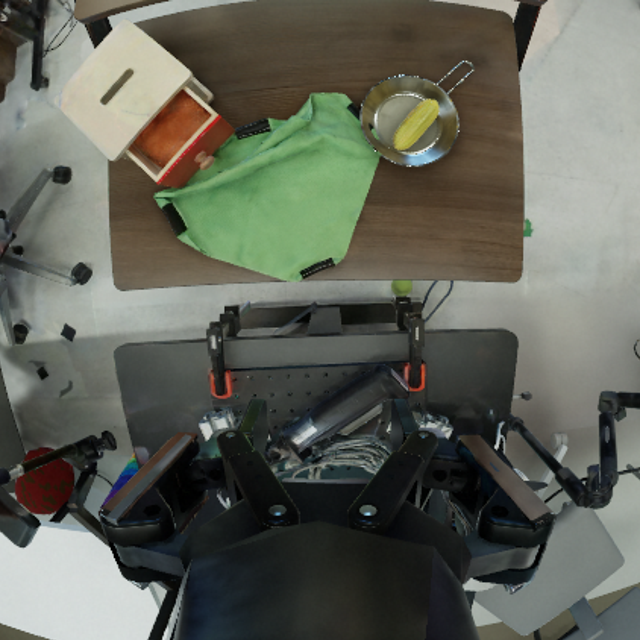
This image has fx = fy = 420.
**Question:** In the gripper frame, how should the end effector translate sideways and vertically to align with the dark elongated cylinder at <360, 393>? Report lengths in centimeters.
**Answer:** 3.4 cm to the right; 11.5 cm down

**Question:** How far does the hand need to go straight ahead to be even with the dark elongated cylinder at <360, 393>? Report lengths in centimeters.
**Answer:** approximately 29.7 cm

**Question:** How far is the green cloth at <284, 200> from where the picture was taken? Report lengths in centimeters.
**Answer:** approximately 54.6 cm

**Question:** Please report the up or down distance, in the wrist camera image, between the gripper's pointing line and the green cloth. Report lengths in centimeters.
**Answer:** 13.1 cm up

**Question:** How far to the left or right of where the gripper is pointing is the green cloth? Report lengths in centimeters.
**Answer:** 6.9 cm to the left

